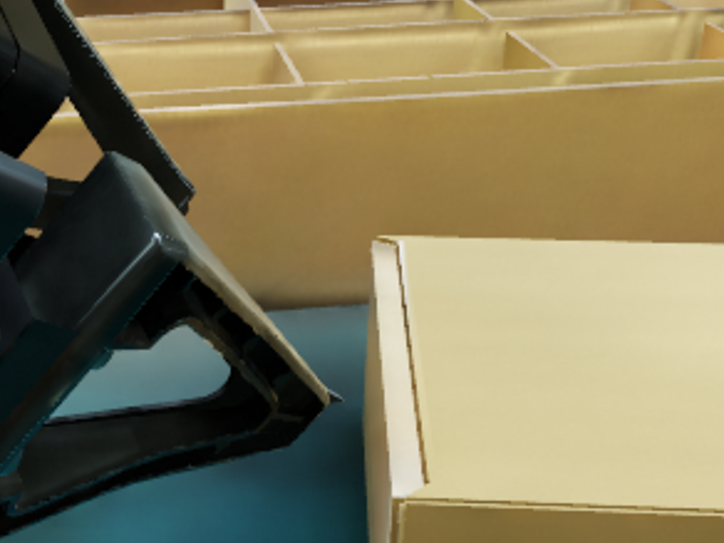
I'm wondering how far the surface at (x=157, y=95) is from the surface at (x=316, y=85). 4.9 centimetres
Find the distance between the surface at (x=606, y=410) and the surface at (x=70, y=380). 12.1 centimetres
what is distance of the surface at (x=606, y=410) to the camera 24.1 centimetres
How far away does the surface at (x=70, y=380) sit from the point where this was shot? 15.3 centimetres
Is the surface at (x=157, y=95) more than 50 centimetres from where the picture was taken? no
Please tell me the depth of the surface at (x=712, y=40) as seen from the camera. 48.1 centimetres
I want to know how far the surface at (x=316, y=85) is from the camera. 38.2 centimetres
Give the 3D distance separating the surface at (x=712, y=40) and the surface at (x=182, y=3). 23.4 centimetres
